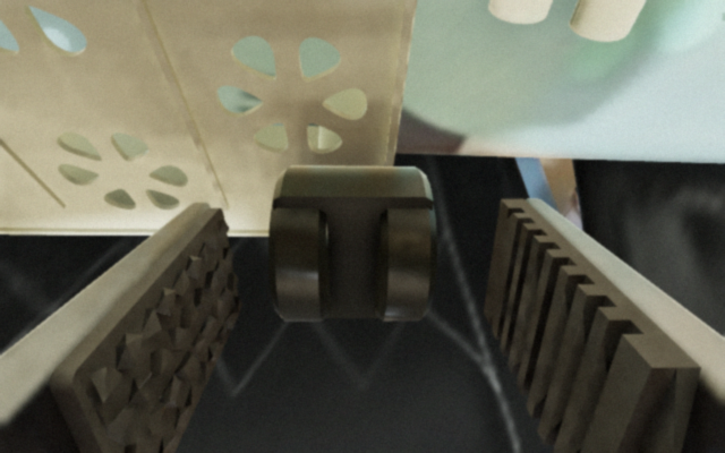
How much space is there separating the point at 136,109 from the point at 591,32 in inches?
4.37

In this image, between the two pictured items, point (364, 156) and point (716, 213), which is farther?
point (716, 213)

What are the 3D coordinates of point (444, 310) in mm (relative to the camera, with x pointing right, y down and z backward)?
(48, 49, -221)

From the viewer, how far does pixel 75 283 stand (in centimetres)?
23.2

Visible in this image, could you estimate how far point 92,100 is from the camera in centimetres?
7.4

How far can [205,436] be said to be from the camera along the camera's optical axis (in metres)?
0.212

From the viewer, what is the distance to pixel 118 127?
0.080 meters

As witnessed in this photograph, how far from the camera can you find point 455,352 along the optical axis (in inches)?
8.49

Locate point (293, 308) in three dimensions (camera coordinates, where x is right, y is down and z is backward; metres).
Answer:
(-0.012, 0.014, -0.065)

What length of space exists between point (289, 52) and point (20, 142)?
65mm

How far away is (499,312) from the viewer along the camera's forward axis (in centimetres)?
6.7

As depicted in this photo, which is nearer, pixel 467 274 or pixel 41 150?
pixel 41 150

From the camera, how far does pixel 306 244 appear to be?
61mm

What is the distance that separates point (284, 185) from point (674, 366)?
0.054 m

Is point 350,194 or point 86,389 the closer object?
point 86,389

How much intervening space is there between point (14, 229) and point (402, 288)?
0.116 metres

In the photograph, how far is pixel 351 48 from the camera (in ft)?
0.218
